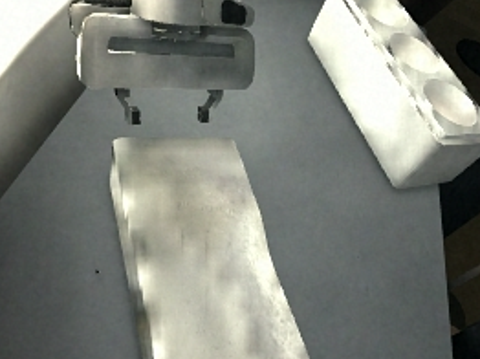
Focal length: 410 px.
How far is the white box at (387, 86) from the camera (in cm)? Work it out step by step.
Physical size ≈ 18.6 cm
Edge pixels: (352, 113), (435, 50)
Size in pixels = √((435 - 352)² + (113 - 50)²) = 104 px
Depth = focal length × physical size / size in pixels = 410 × 18.6 / 104 = 73.3 cm
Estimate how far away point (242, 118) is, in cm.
66.9
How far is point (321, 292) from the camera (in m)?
0.542
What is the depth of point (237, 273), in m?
0.424
